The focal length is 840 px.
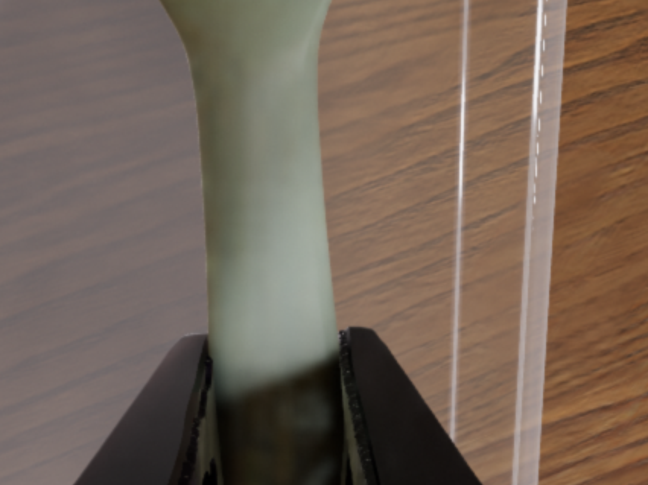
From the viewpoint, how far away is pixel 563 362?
26.7 cm

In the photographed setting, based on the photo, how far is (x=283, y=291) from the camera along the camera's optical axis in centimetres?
8.6

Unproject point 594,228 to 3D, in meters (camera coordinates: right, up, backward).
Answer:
(0.081, 0.004, -0.257)

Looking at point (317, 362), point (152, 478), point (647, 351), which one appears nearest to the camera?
point (152, 478)

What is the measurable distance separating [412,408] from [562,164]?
0.182 meters

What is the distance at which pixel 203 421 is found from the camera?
0.078 m

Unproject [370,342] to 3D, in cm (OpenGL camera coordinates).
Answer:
(0.5, -1.1, -9.2)

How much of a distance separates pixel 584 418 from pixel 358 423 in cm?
22.1

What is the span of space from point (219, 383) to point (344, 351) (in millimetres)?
14

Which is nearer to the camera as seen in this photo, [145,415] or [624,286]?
[145,415]

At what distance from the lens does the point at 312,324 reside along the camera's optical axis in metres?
0.088

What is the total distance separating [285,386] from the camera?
90 mm

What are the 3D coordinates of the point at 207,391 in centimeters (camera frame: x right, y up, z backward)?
(-1.2, -1.5, -8.4)

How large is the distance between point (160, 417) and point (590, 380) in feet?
0.735

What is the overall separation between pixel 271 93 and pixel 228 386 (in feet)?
0.105

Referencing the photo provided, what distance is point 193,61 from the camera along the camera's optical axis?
3.04 inches

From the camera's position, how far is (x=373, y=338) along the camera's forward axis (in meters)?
0.094

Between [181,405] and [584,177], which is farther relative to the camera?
[584,177]

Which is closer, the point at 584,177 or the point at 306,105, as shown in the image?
the point at 306,105

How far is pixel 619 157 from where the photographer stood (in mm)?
253

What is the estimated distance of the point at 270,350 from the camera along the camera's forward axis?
0.088 meters

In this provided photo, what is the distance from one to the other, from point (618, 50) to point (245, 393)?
0.629 ft

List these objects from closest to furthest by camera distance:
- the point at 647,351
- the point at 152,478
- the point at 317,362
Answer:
the point at 152,478 → the point at 317,362 → the point at 647,351
